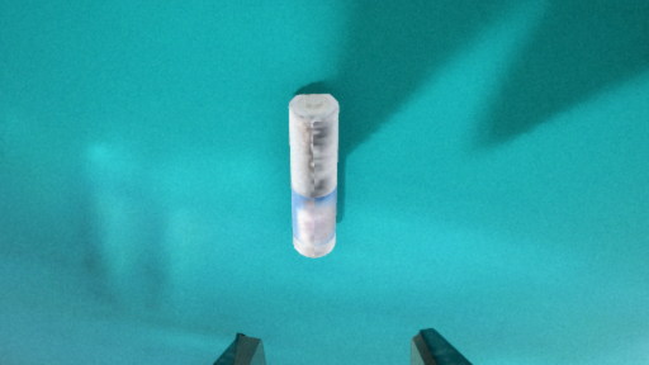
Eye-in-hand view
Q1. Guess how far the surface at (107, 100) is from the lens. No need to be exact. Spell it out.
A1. fifteen centimetres

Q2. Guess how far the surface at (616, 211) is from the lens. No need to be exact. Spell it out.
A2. eighteen centimetres

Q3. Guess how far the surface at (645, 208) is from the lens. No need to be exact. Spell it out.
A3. eighteen centimetres

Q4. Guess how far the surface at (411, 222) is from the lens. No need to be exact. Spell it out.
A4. eighteen centimetres

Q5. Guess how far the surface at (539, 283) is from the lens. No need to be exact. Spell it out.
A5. twenty-one centimetres

